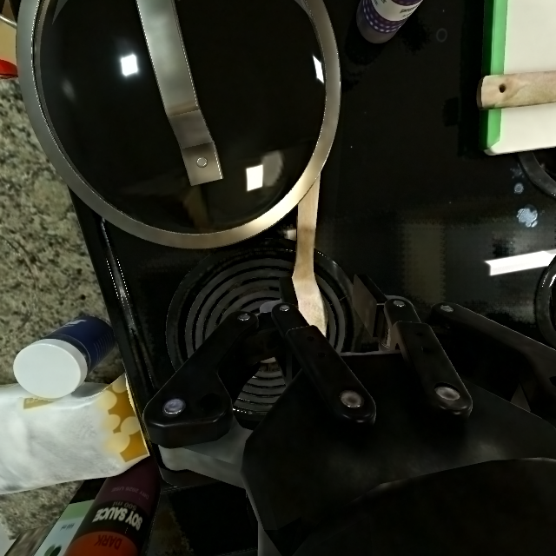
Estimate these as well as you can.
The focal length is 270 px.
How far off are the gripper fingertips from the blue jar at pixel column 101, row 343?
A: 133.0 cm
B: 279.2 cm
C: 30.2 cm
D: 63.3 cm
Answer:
C: 30.2 cm
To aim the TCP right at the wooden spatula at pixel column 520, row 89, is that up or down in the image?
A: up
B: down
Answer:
A: up
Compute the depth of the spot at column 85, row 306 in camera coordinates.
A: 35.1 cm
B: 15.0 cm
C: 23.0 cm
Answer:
A: 35.1 cm
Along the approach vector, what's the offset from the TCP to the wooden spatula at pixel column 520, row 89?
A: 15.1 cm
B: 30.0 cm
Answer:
A: 15.1 cm
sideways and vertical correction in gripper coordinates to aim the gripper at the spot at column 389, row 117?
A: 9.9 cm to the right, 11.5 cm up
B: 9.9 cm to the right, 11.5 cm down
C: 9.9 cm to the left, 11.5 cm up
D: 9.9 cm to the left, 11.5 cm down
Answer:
A: 9.9 cm to the right, 11.5 cm up
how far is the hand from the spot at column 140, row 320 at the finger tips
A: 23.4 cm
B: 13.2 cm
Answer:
A: 23.4 cm
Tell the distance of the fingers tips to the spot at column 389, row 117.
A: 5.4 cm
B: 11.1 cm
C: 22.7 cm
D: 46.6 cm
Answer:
C: 22.7 cm
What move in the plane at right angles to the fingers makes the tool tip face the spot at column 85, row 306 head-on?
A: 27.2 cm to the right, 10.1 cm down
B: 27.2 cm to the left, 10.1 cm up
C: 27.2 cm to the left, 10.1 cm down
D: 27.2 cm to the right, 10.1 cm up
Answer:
C: 27.2 cm to the left, 10.1 cm down
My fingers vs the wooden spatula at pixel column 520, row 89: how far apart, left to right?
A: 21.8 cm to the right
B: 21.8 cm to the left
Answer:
A: 21.8 cm to the right
